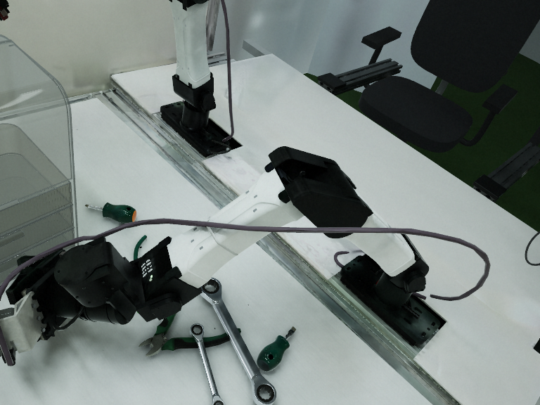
* **the small silver ratchet wrench at (212, 388) z distance from camera (cm):** 71.0
* **the green handled cutting pliers at (177, 342) z distance from camera (cm):** 74.6
* **the large silver ratchet wrench at (239, 342) z distance from camera (cm):** 76.3
* **pixel (292, 146) z distance from camera (cm):** 122.6
* **the green screwdriver at (266, 364) z distance from camera (cm):** 74.0
* **pixel (311, 238) z distance from camera (cm):** 99.5
* **camera depth of pixel (444, 289) (cm):** 97.4
* **depth of pixel (351, 146) (cm):** 128.8
